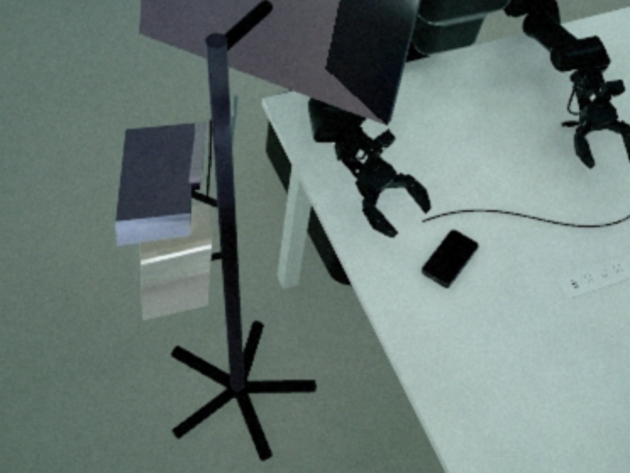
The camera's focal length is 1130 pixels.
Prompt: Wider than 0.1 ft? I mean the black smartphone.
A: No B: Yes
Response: B: Yes

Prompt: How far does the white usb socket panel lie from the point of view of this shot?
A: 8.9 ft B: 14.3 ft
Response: A: 8.9 ft

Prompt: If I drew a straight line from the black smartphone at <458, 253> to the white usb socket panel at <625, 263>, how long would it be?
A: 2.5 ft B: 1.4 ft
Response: B: 1.4 ft

